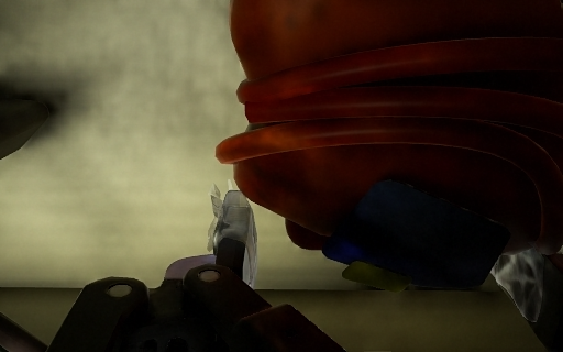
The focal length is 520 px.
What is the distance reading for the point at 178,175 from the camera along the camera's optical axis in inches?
9.36

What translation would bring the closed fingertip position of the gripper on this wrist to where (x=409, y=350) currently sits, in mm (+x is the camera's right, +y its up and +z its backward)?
(23, -60, -32)

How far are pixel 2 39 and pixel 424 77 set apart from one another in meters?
0.191

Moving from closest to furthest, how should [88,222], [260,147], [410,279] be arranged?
[260,147], [410,279], [88,222]

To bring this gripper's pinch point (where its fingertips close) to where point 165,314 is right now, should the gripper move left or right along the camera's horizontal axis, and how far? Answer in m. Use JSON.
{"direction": "left", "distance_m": 0.054}

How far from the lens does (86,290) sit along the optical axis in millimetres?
108

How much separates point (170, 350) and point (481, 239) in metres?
0.073

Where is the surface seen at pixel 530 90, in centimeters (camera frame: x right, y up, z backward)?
(4.9, 1.7, -10.3)

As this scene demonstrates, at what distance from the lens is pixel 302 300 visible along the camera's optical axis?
0.813ft

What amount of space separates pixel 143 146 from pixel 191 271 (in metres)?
0.130

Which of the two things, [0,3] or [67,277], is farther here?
[67,277]

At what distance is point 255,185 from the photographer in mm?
138

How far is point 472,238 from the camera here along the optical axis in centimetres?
11.6

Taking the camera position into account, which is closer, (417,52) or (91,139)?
(417,52)

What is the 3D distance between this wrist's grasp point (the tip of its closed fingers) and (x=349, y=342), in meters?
0.069

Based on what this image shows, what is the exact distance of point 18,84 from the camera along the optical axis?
22.5 centimetres

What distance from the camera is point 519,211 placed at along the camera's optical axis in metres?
0.126

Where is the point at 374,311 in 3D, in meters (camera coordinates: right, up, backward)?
(0.043, -0.063, -0.240)

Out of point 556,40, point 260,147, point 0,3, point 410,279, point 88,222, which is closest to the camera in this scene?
point 556,40

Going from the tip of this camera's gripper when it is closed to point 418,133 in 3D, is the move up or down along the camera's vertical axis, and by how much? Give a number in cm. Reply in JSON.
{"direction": "up", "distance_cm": 2.0}

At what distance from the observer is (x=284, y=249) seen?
0.820 ft

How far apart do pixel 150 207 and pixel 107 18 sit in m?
0.085

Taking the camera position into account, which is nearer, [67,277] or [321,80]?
[321,80]

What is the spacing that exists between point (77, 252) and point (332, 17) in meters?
0.202

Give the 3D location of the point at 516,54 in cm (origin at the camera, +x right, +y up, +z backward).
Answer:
(3.9, 2.0, -8.7)

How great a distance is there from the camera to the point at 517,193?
12.1 cm

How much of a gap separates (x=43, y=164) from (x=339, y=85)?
185mm
